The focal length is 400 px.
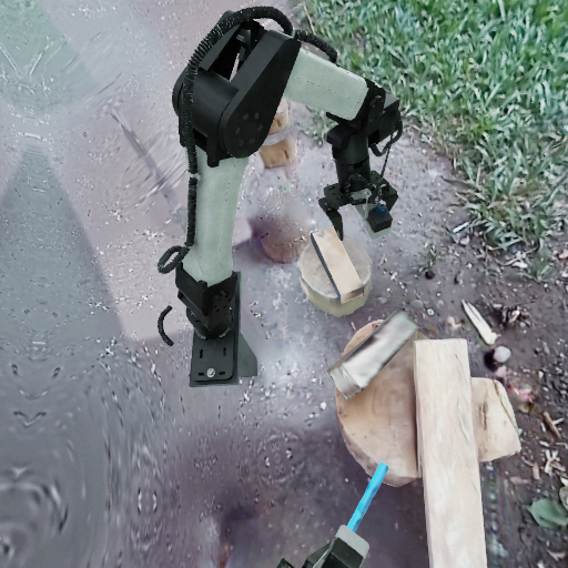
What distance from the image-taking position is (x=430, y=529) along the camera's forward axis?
21.01 inches

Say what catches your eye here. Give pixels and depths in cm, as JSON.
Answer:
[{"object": "light wooden plank", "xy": [440, 414], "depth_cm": 54.6}, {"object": "blue marker pen", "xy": [369, 488], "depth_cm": 51.1}, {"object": "rectangular block", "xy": [328, 245], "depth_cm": 89.9}]

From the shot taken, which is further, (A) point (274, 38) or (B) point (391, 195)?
(B) point (391, 195)

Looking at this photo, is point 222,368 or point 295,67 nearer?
point 295,67

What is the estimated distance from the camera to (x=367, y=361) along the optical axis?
59.2 centimetres

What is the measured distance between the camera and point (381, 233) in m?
0.65

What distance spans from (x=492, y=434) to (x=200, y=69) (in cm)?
60.2

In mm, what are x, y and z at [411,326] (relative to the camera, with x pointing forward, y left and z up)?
(626, -199, -67)

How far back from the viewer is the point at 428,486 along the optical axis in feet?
1.77

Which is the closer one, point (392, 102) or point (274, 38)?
point (274, 38)

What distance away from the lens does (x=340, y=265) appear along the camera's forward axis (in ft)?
2.85

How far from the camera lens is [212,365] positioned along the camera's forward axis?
2.140ft

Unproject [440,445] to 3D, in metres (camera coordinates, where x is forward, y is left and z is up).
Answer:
(0.542, -0.214, -0.220)

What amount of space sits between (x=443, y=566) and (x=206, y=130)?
618 mm

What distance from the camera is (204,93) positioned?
399 mm

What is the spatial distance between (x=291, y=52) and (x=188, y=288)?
0.33 metres

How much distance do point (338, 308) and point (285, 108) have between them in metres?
0.66

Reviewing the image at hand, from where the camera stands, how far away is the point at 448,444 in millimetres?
542
